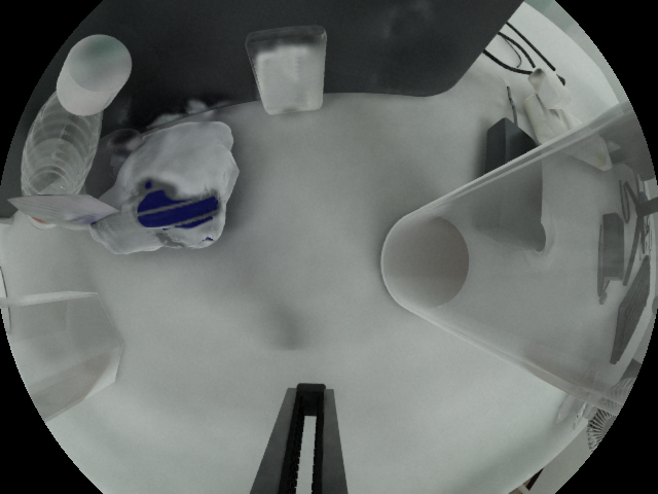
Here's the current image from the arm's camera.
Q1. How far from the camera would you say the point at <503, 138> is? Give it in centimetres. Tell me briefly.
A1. 13.0 cm from the camera.

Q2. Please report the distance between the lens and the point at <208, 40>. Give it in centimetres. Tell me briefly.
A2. Somewhere near 7.4 cm.

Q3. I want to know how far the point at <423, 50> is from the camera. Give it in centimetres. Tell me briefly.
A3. 9.6 cm from the camera.

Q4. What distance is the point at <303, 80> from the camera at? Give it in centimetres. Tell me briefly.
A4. Roughly 11.3 cm from the viewpoint.

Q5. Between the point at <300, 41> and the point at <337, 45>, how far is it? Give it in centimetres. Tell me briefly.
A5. About 2.7 cm.

